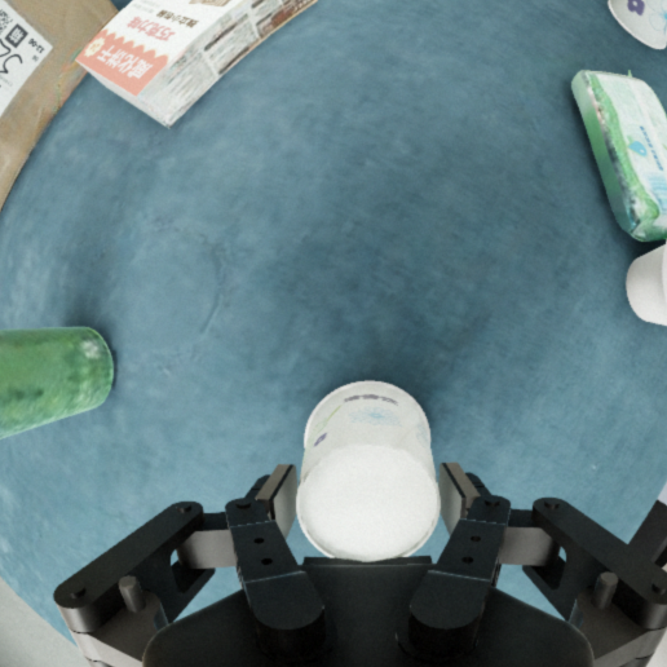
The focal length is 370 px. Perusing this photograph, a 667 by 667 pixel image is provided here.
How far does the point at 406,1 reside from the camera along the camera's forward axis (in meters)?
0.198

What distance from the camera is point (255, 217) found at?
20.8cm

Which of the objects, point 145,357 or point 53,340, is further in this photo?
point 145,357

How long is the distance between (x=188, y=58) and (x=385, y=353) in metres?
0.222

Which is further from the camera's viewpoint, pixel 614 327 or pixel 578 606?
pixel 614 327

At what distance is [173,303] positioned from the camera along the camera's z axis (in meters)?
0.213

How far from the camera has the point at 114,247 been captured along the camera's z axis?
0.217 m

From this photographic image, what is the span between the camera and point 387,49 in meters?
0.200

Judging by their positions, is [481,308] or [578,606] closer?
[578,606]

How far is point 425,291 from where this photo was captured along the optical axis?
200mm

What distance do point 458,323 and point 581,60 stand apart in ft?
0.806

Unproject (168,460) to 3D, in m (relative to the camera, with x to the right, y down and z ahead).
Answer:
(-0.109, 0.081, 0.215)

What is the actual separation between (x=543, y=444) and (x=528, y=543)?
0.430ft

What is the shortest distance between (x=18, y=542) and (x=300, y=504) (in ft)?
1.184

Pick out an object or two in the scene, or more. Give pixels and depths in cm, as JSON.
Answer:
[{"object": "green wet wipes pack", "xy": [641, 203], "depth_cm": 15.9}]

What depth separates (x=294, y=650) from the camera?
4.3 centimetres

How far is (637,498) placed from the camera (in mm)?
186

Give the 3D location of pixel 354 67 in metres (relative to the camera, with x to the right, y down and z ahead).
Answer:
(0.010, -0.178, 0.202)
